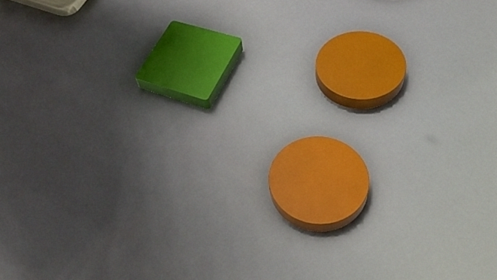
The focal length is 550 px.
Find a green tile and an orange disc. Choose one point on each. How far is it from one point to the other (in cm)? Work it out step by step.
Green tile: pixel (201, 63), depth ≈ 16.9 cm
Orange disc: pixel (376, 58), depth ≈ 16.0 cm
Difference in the image plane ≈ 5.1 cm
Depth difference = 16.9 - 16.0 = 0.9 cm
Distance = sqrt(difference in the image plane^2 + depth difference^2) = sqrt(5.1^2 + 0.9^2) = 5.2 cm
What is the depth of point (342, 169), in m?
0.142
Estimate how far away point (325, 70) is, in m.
0.160
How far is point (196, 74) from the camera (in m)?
0.166
